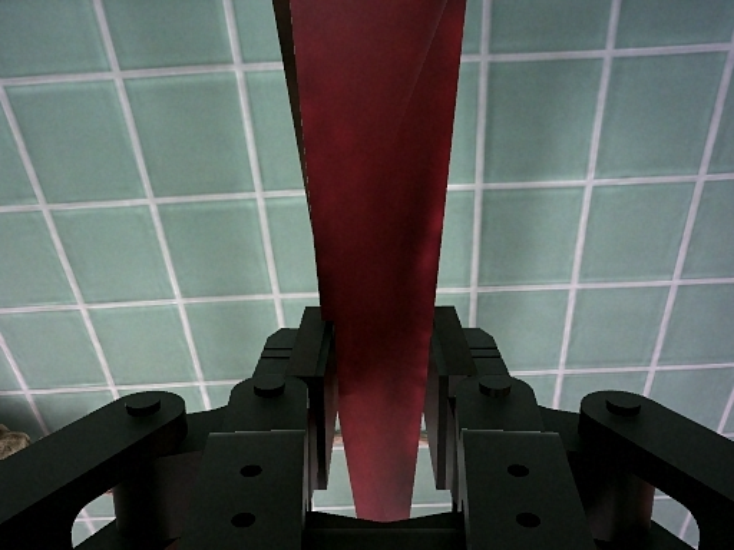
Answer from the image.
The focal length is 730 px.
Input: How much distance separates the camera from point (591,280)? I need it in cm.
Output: Around 27.9 cm
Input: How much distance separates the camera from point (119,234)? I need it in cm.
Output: Around 26.5 cm
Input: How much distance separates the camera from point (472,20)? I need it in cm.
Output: Around 21.8 cm
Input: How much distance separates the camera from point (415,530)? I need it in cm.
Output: Around 8.2 cm
